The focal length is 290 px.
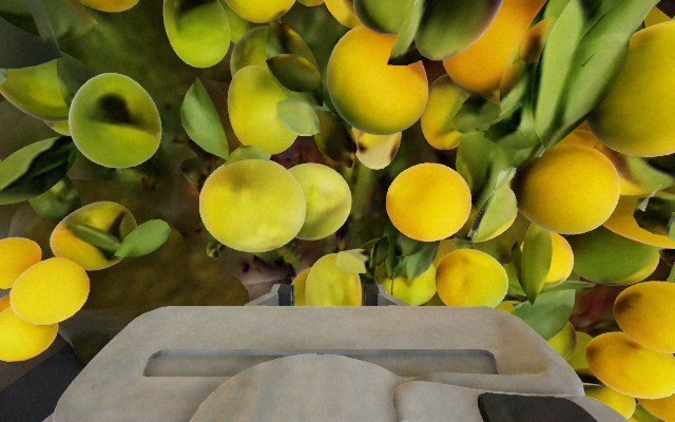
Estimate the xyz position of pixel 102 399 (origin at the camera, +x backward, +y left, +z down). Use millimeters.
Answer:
(-99, 80, 64)

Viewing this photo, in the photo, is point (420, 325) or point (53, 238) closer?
point (420, 325)

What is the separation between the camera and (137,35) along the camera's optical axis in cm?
30.6

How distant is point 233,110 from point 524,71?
16.7 centimetres

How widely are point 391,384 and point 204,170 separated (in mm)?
273

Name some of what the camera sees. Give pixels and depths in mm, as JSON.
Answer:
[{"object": "orange", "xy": [438, 213], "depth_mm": 168}, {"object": "citrus fruit", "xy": [109, 114], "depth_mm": 185}]

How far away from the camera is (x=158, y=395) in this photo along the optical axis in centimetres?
10.0

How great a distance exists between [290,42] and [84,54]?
0.297 meters

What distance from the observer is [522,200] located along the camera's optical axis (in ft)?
0.594

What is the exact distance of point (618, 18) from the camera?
0.386 ft

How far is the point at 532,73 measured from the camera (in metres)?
0.135

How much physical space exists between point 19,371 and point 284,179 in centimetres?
36.5

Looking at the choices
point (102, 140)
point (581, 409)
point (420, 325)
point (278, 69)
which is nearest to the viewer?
point (581, 409)

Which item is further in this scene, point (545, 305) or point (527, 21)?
point (545, 305)

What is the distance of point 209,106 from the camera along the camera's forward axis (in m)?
0.185

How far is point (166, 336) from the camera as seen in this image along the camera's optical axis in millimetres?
133

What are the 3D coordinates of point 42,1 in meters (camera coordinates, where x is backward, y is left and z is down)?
(-0.173, 0.177, -0.126)

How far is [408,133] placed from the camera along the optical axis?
0.305 metres
